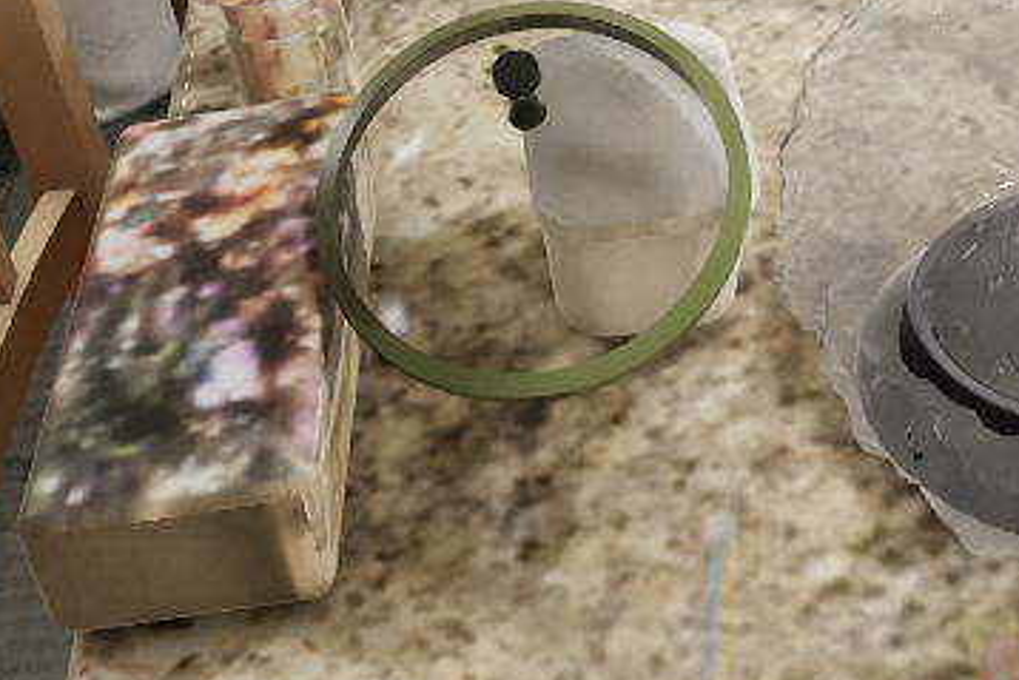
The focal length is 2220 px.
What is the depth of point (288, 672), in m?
0.693
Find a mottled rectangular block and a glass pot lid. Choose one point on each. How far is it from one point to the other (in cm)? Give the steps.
Mottled rectangular block: at (246, 493), depth ≈ 68.3 cm
Glass pot lid: at (587, 155), depth ≈ 73.6 cm
Difference across the image ≈ 14.9 cm
Depth difference = 73.6 - 68.3 = 5.3 cm
Straight-line distance = sqrt(difference across the image^2 + depth difference^2) = sqrt(14.9^2 + 5.3^2) = 15.8 cm
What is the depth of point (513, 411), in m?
0.763
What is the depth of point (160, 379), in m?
0.728
